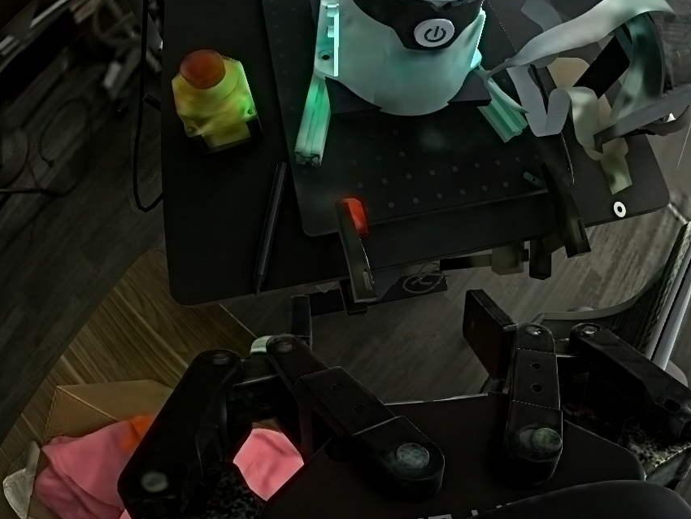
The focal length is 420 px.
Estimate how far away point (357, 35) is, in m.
0.327
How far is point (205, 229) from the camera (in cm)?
40.8
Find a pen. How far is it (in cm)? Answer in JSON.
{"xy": [280, 182], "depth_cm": 41.0}
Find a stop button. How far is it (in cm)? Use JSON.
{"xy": [223, 81], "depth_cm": 37.0}
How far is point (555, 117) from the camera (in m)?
0.383
